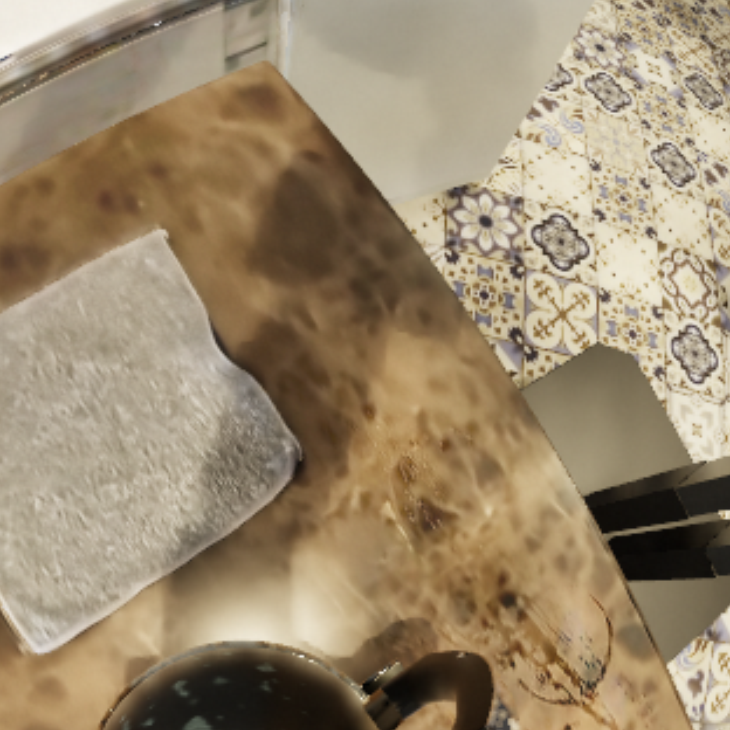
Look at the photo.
the black kettle at pixel [246, 717] range from camera (m): 0.220
depth to pixel [26, 684] (m): 0.292
pixel [141, 228] camera depth (m): 0.388
pixel [424, 422] or pixel [717, 572] in front: pixel [424, 422]
pixel [644, 518] distance from viewpoint (m): 0.937
